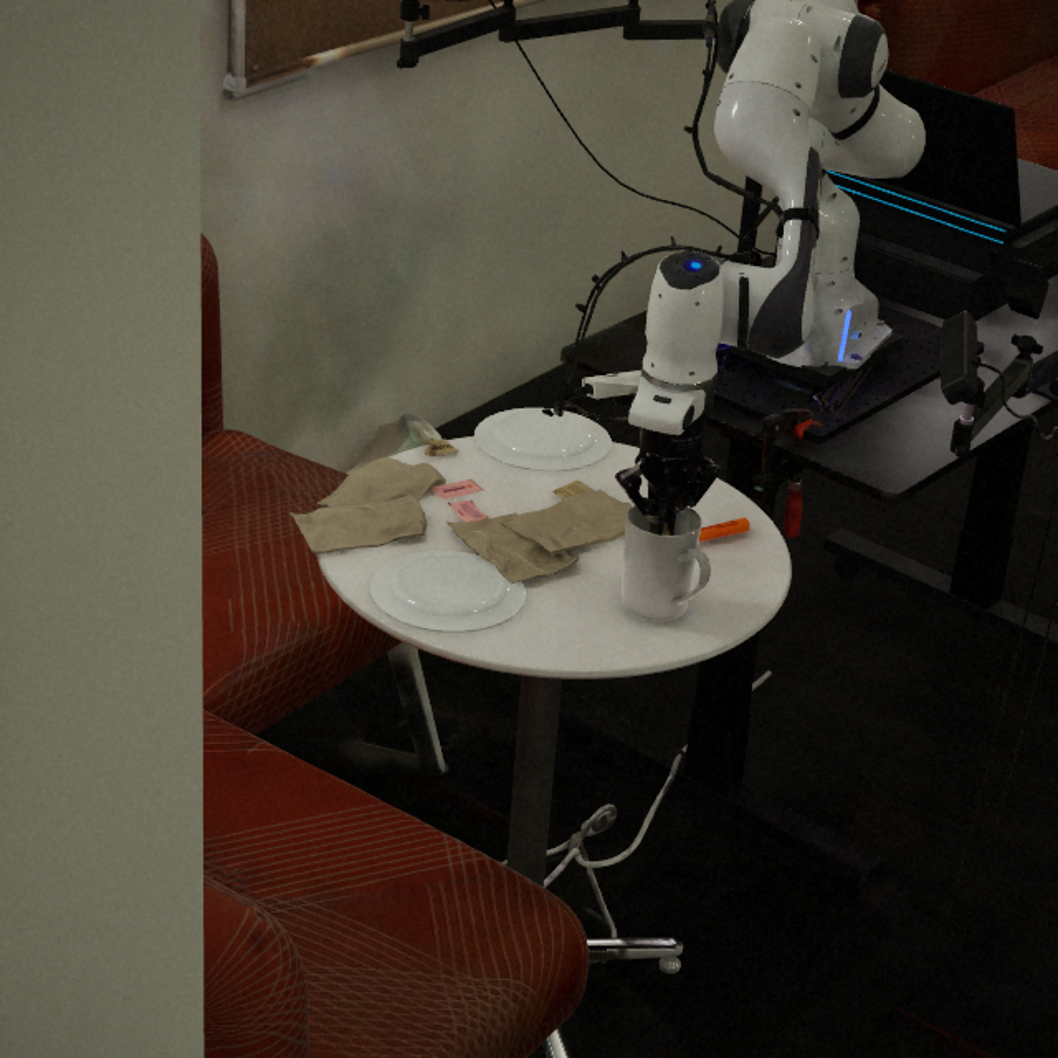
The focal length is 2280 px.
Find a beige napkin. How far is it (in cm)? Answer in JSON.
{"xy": [326, 534], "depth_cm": 288.2}
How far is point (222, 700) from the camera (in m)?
3.080
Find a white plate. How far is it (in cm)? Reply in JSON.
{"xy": [438, 597], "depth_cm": 274.8}
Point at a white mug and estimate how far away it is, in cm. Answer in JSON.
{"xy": [650, 577], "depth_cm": 272.8}
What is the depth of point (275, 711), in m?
3.187
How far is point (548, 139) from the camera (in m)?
4.521
